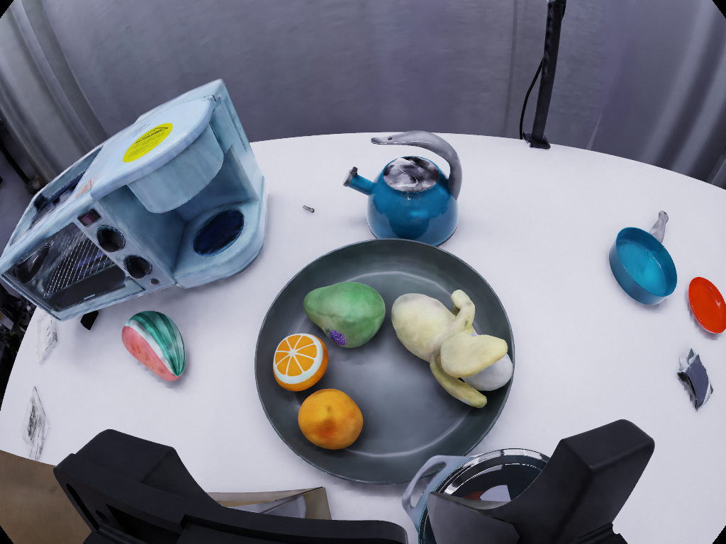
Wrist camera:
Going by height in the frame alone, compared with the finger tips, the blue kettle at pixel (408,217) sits higher.
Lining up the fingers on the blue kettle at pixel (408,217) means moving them 5 centimeters to the right and 14 centimeters up.
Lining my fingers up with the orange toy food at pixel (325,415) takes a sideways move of 3 centimeters to the left.
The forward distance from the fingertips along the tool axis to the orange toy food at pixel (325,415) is 10 centimeters.
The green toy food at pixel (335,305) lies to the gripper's left.
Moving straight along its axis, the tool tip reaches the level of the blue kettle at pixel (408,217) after 24 centimeters.
